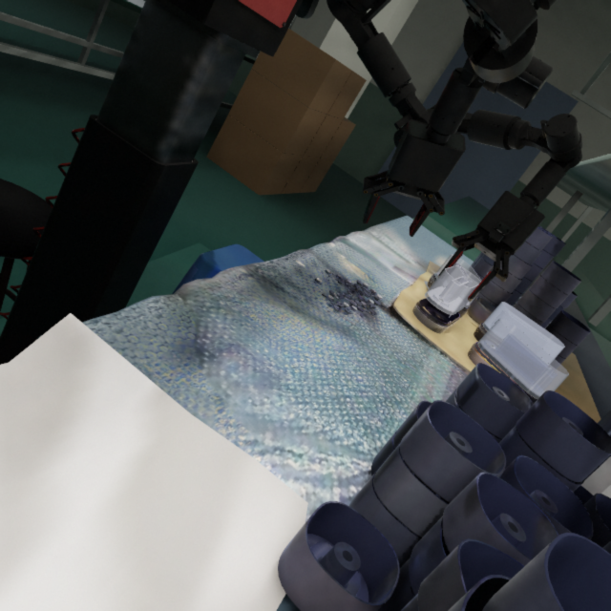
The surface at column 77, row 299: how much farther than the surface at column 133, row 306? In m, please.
The surface at column 77, row 299 is 0.430 m farther back.
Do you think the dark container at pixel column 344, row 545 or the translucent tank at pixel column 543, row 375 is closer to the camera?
The dark container is nearer the lens.
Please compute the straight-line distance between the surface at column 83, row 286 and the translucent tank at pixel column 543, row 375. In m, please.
About 0.861 m, straight-line.
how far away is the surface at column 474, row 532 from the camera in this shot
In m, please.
0.394 m, roughly.
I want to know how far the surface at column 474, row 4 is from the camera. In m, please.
I'd estimate 0.447 m.
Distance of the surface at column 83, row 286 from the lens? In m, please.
Close to 1.029 m.
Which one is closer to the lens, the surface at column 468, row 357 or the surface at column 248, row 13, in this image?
It's the surface at column 248, row 13.
